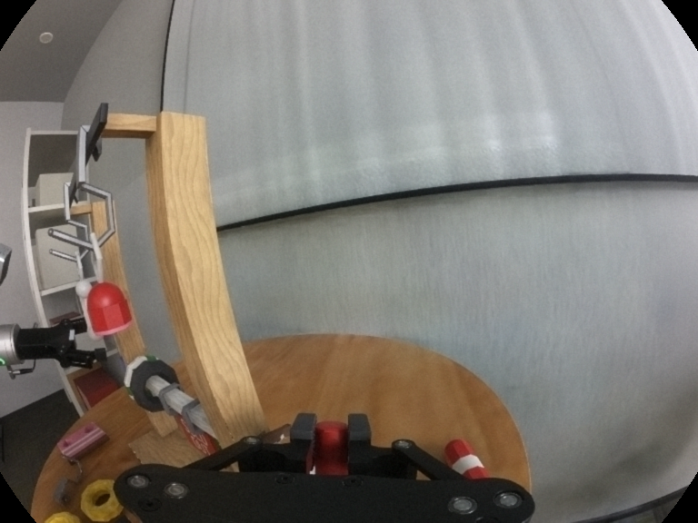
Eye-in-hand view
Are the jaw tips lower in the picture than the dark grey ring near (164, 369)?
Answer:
yes
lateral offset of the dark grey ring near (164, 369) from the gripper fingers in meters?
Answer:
0.17 left
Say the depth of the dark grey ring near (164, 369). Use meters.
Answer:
0.22
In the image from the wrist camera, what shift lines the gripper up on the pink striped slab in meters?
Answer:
0.32 left, then 0.14 down
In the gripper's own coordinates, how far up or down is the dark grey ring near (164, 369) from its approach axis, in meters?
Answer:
0.02 down
